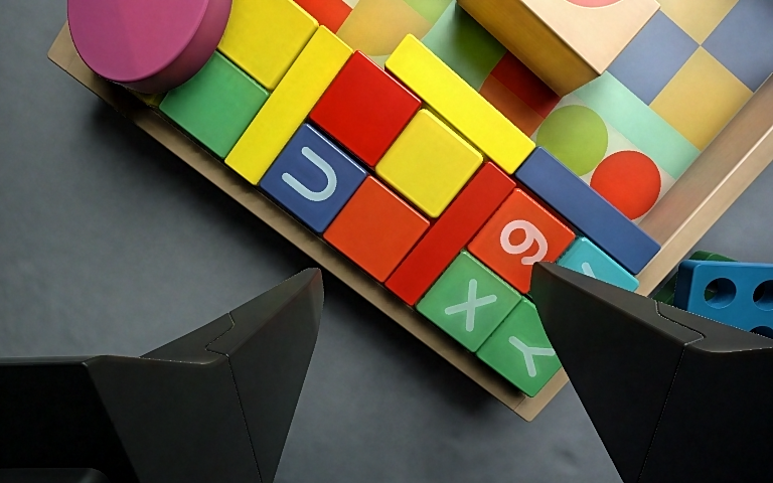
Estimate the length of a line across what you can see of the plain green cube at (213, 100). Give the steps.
True size: about 2.5 cm
Endpoints: (188, 80), (247, 127)
Size in the image = sqrt((247 - 188)^2 + (127 - 80)^2) = 75 px
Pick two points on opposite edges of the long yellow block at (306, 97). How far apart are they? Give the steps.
True size: about 5.9 cm
Endpoints: (247, 181), (345, 43)
Size in the image = sqrt((345 - 247)^2 + (181 - 43)^2) = 169 px
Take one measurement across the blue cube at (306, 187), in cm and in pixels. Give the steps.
True size: about 2.9 cm
Endpoints: (288, 210), (338, 148)
Size in the image = sqrt((338 - 288)^2 + (210 - 148)^2) = 80 px
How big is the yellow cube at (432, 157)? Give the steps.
True size: about 2.9 cm
Endpoints: (402, 196), (454, 131)
Size in the image = sqrt((454 - 402)^2 + (196 - 131)^2) = 83 px
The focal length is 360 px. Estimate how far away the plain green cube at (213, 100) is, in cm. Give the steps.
Depth = focal length * true size / size in the image = 360 * 2.5 / 75 = 12.0 cm
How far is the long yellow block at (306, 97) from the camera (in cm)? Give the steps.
Depth = focal length * true size / size in the image = 360 * 5.9 / 169 = 12.6 cm
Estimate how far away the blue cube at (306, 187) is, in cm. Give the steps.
Depth = focal length * true size / size in the image = 360 * 2.9 / 80 = 13.1 cm
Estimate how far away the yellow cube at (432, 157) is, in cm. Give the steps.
Depth = focal length * true size / size in the image = 360 * 2.9 / 83 = 12.6 cm
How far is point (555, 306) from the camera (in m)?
0.09
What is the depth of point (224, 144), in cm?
12.8
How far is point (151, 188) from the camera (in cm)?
16.7
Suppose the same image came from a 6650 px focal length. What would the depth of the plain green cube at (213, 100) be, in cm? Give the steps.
Depth = focal length * true size / size in the image = 6650 * 2.5 / 75 = 221.7 cm
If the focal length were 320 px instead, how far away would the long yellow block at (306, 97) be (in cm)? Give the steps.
Depth = focal length * true size / size in the image = 320 * 5.9 / 169 = 11.2 cm
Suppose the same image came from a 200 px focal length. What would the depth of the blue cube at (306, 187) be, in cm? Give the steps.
Depth = focal length * true size / size in the image = 200 * 2.9 / 80 = 7.2 cm
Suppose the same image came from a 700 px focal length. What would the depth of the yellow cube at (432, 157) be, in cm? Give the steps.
Depth = focal length * true size / size in the image = 700 * 2.9 / 83 = 24.5 cm
